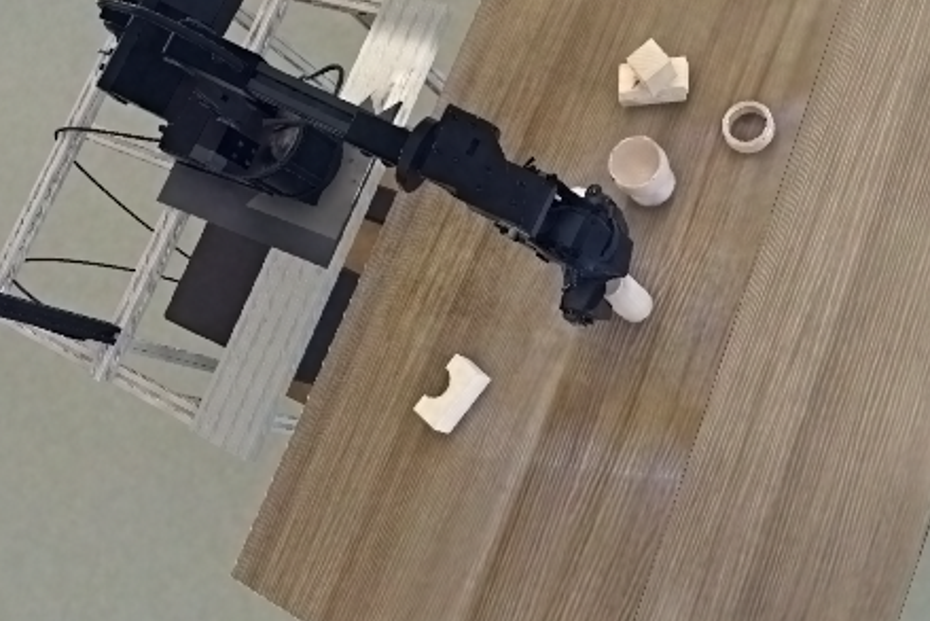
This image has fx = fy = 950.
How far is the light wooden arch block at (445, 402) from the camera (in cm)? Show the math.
Actual span ≈ 6.4 cm
Edge pixels: (429, 423), (475, 364)
Span in pixels = √((475 − 429)² + (423 − 364)²) = 75 px
Depth = focal length × actual span / span in pixels = 950 × 6.4 / 75 = 81.1 cm
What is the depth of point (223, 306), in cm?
130.2
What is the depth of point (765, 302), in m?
0.65
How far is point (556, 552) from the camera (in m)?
0.79
